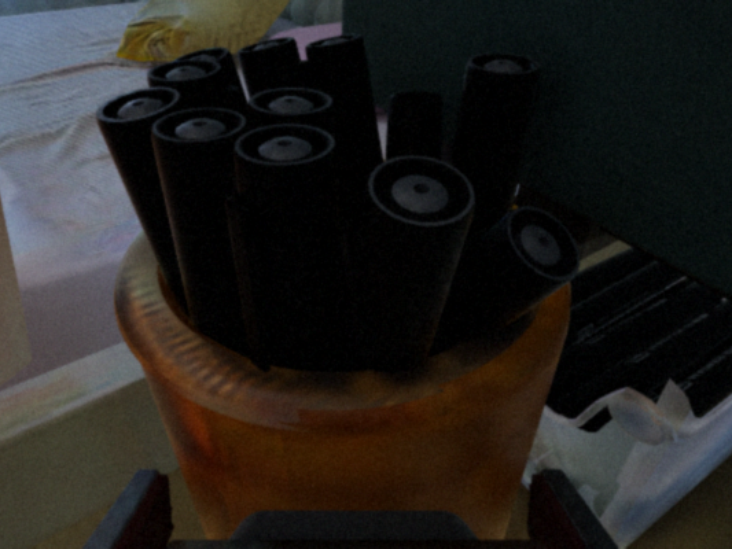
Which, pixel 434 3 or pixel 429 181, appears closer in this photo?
pixel 429 181

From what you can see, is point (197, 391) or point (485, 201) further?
point (485, 201)

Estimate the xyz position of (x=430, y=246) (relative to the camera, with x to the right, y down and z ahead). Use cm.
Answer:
(0.8, -0.3, 6.3)

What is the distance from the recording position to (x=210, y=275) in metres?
0.083

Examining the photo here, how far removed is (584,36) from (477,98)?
34 millimetres

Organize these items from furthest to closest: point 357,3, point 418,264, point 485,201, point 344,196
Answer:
point 357,3, point 344,196, point 485,201, point 418,264

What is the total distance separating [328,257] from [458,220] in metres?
0.022

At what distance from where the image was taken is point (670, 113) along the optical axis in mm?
106

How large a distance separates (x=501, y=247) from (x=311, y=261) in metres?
0.029

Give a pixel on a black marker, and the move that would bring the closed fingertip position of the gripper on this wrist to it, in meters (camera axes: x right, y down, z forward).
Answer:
(614,301), offset (0.112, -0.044, 0.103)

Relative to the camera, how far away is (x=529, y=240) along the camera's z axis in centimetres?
8.0

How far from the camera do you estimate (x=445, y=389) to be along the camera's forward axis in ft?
0.274

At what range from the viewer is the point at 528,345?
9.2 cm

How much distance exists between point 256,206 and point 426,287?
2.5cm

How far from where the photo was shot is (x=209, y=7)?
1.557 metres

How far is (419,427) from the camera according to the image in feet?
0.267

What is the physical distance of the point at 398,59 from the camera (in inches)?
6.47

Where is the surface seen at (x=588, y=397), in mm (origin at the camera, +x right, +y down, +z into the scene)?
(78, 43, 186)
